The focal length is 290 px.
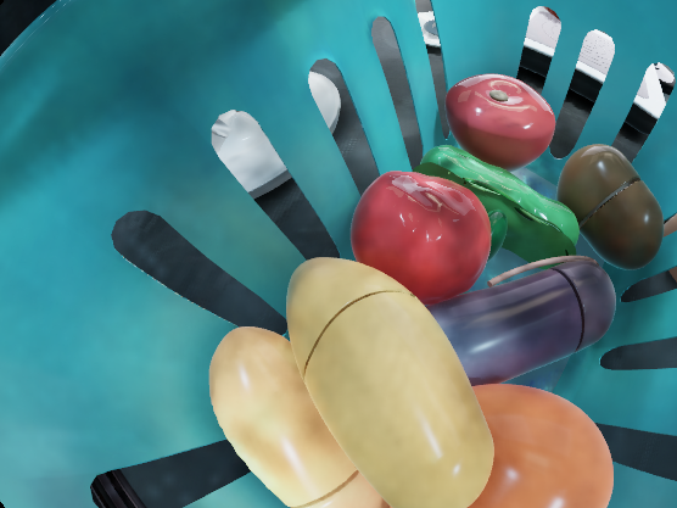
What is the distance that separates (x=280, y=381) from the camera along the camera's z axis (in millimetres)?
66

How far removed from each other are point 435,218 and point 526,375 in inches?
3.00

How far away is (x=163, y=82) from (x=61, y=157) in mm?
26

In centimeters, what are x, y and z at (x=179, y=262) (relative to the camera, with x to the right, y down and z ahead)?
(-9.2, 0.5, 15.1)

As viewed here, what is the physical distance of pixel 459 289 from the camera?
0.269 feet

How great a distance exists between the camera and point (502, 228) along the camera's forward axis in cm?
8.5

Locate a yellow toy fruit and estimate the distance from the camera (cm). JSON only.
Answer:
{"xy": [379, 378], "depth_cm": 4.4}

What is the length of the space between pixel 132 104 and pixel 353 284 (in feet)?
0.200

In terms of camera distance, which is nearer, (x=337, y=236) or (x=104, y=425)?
(x=104, y=425)

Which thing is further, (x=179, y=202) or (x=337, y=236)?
(x=337, y=236)

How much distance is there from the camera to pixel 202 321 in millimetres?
79

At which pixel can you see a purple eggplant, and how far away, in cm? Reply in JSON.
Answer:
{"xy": [549, 329], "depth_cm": 6.8}

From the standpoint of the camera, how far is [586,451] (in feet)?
0.107

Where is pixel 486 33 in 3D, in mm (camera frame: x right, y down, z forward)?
(70, -105, 98)

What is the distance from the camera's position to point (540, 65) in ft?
0.464

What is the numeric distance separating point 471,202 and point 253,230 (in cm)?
6.5

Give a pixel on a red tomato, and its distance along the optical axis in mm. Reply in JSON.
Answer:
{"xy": [491, 128], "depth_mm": 96}

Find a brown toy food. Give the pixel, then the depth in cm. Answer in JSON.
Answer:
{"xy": [603, 179], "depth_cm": 7.5}

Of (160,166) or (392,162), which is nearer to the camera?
(160,166)

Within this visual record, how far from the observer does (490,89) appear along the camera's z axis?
100 millimetres

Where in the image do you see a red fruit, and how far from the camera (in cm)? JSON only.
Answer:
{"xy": [417, 212], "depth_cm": 7.6}

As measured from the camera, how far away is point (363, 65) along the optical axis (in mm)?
80
